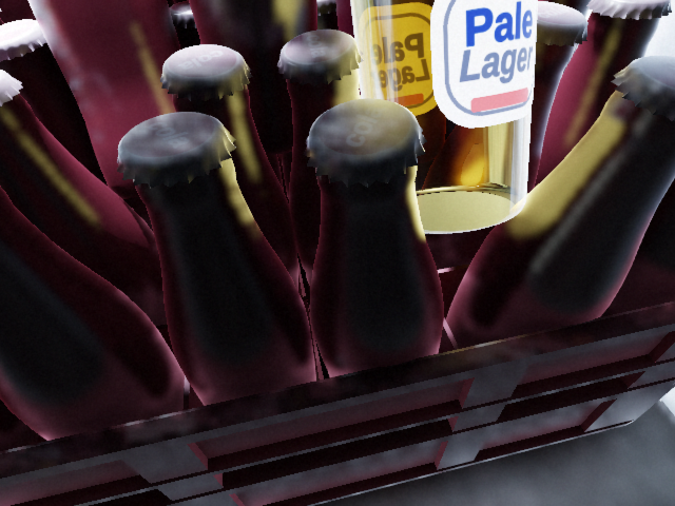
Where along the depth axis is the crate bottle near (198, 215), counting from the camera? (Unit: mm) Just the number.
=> 106
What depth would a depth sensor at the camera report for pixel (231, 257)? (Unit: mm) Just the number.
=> 118
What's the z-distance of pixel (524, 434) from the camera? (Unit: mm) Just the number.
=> 231
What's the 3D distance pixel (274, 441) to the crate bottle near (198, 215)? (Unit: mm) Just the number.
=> 103
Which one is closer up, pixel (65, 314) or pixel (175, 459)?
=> pixel (65, 314)
